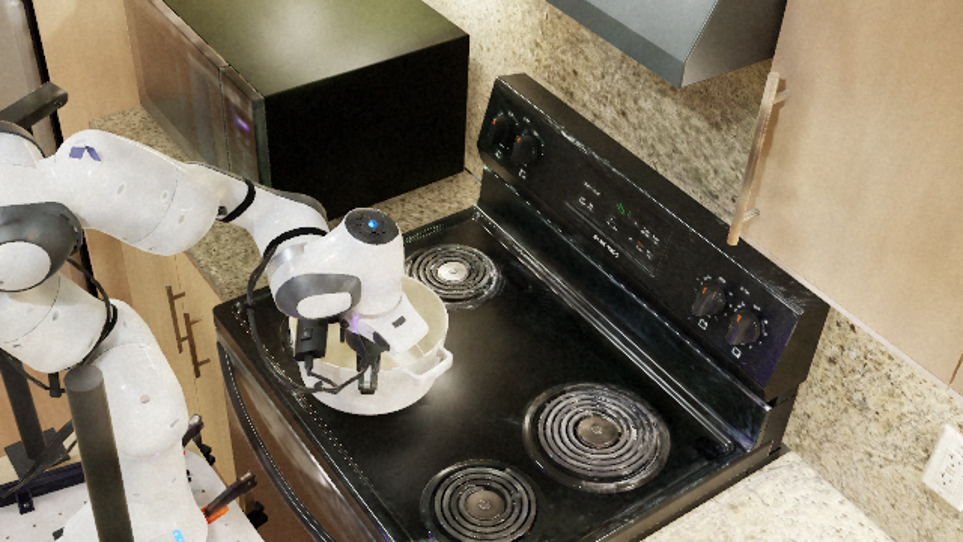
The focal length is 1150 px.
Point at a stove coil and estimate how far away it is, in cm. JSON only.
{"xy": [491, 506], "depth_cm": 169.7}
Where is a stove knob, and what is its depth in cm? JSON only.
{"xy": [713, 295], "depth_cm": 173.8}
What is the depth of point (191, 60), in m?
2.180
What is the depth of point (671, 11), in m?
1.166
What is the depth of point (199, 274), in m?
2.293
